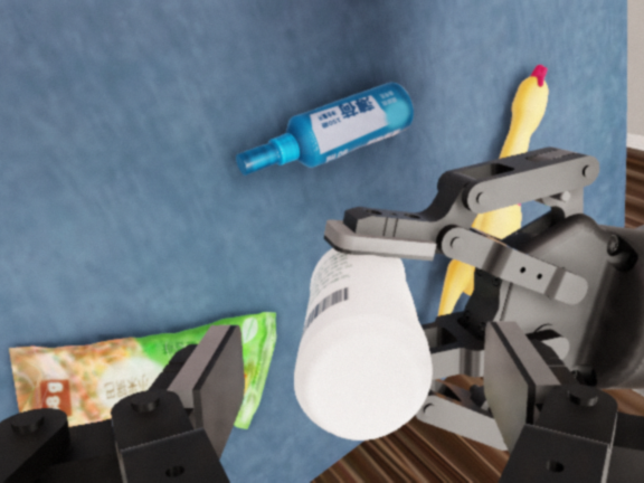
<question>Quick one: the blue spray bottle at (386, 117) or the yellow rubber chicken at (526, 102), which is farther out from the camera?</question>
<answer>The yellow rubber chicken</answer>
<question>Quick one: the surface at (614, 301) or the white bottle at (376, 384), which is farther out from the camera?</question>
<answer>The surface at (614, 301)</answer>
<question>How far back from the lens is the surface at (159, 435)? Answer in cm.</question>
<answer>9.8 cm</answer>
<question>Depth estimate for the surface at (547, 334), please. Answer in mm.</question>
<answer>230 mm</answer>
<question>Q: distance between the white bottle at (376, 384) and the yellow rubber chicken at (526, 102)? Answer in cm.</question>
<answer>52.5 cm</answer>
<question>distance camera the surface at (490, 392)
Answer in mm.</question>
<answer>143 mm</answer>
